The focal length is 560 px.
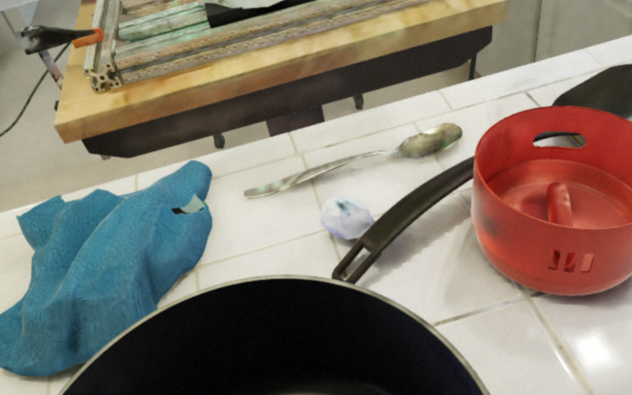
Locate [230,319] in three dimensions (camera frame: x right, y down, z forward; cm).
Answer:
(-4.1, 5.9, 27.2)

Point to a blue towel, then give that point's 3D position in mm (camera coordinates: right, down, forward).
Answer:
(92, 254), at (-162, 41, 406)

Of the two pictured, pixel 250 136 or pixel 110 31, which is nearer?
pixel 110 31

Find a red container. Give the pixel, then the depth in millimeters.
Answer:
(519, 226), 347 millimeters

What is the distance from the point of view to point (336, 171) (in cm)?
50.6

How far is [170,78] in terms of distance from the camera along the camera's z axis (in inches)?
29.49

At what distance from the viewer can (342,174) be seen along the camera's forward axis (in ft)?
1.65

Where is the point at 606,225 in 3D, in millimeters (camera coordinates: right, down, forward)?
(209, 20, 409)

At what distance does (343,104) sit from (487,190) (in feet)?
6.07

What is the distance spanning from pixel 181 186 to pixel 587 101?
0.37m

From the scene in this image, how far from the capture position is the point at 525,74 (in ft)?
1.84

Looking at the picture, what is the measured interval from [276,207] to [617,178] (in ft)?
0.88

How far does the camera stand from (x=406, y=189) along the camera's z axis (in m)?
0.47

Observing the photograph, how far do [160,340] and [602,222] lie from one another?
1.054 feet

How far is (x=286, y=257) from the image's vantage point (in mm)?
443

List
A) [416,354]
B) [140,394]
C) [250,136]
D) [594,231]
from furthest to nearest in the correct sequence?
[250,136] > [594,231] > [140,394] > [416,354]

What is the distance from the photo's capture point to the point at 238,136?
2.14 metres

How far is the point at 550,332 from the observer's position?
0.36 metres

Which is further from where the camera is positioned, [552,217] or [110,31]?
[110,31]

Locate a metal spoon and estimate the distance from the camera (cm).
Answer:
[419, 150], 50.5 cm
